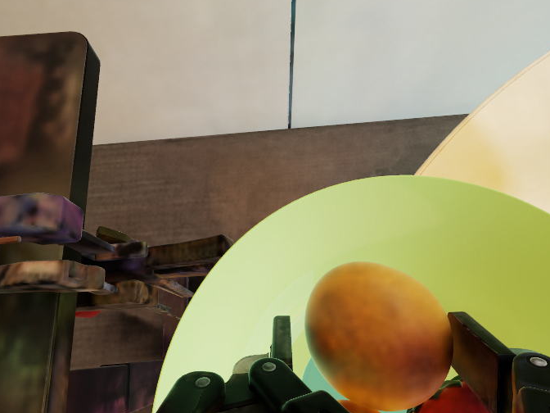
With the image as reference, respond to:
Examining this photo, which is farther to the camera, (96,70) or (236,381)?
(96,70)

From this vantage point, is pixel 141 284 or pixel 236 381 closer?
pixel 236 381

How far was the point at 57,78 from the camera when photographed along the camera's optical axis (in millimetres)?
293

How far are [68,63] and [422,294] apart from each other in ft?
0.989

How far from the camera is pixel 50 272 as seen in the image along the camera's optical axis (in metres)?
0.200

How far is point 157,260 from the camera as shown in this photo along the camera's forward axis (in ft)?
0.972

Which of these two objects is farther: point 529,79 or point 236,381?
point 529,79

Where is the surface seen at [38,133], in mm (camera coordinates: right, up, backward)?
(-170, 52, -276)

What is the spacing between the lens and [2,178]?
0.264m

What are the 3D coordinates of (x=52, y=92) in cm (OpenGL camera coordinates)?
(-16.7, 8.6, -28.9)

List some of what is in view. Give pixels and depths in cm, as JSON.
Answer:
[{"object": "yellow orange peach", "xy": [391, 324], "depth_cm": 13.1}]

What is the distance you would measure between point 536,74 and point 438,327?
191 millimetres

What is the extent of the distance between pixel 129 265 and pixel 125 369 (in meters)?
0.487

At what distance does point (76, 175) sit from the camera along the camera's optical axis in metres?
0.269

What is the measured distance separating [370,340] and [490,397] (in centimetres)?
4.1

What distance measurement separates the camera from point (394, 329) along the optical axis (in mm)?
131

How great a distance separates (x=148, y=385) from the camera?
2.548ft

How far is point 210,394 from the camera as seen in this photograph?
0.329ft
